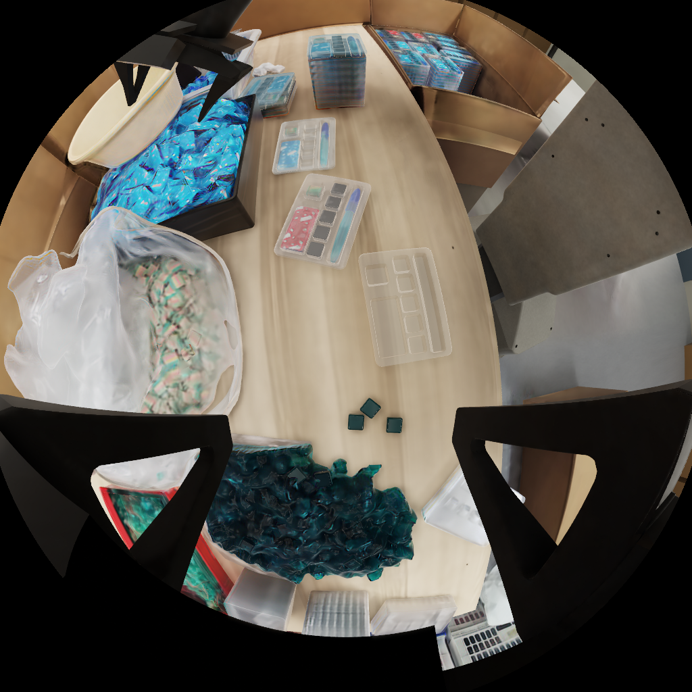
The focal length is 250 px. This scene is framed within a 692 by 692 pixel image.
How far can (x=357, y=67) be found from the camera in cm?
25.1

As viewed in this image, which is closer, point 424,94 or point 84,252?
point 84,252

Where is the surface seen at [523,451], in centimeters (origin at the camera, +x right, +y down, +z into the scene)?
(90.1, 53.7, 98.3)

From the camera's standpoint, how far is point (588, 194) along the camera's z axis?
15.0 centimetres

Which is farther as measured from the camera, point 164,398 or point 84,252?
point 164,398

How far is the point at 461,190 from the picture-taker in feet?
2.734

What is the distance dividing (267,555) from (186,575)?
0.895 ft

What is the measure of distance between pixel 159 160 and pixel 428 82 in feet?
2.962

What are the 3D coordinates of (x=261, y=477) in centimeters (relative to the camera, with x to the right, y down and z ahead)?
(-11.0, 17.2, 28.7)

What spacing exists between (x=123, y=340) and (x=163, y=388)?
0.105 metres

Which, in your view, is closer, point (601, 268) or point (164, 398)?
point (601, 268)

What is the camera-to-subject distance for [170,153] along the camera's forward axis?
9.56 inches

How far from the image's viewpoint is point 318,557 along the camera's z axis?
0.276 meters

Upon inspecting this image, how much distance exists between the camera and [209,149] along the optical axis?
0.263 meters

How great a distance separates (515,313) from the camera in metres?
0.625

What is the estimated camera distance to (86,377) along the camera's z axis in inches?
6.89

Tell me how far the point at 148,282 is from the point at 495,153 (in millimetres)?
1028
